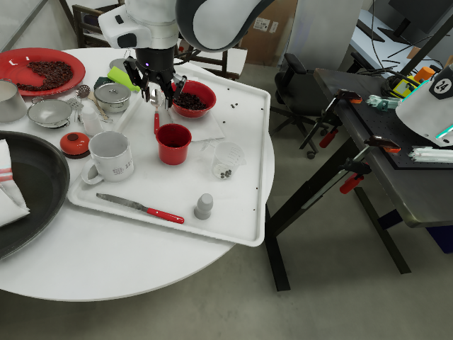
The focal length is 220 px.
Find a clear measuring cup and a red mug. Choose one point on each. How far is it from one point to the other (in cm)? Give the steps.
Clear measuring cup: pixel (225, 170), depth: about 55.8 cm
Red mug: pixel (176, 154), depth: about 56.0 cm
Gap in the image plane: about 13.2 cm
Depth gap = 56.0 - 55.8 = 0.2 cm
Straight-line distance = sqrt(gap in the image plane^2 + depth gap^2) = sqrt(13.2^2 + 0.2^2) = 13.2 cm
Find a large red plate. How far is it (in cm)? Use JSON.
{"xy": [19, 72], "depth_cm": 67.7}
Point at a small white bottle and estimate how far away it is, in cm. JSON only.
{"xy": [93, 122], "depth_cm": 57.5}
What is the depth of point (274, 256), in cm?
120.5
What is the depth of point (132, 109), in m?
0.66
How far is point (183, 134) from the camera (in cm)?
59.9
